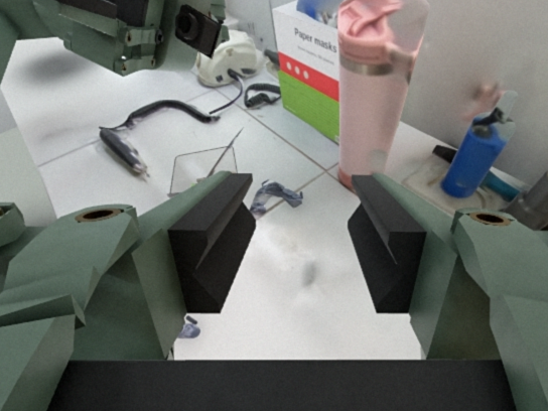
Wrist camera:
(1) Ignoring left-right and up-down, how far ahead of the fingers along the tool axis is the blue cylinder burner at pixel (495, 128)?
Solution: Approx. 0.244 m.
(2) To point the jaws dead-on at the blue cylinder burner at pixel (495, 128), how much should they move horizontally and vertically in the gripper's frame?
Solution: Right by 0.231 m, up by 0.009 m.
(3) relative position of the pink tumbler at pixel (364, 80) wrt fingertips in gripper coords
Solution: Right by 0.066 m, up by 0.059 m, forward by 0.239 m.
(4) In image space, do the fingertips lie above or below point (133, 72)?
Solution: Below.
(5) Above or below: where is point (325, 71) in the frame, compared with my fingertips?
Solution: Above.
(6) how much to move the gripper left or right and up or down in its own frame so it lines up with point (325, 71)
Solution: Right by 0.034 m, up by 0.085 m.
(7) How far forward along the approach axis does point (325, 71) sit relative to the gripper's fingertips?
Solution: Approx. 0.405 m.
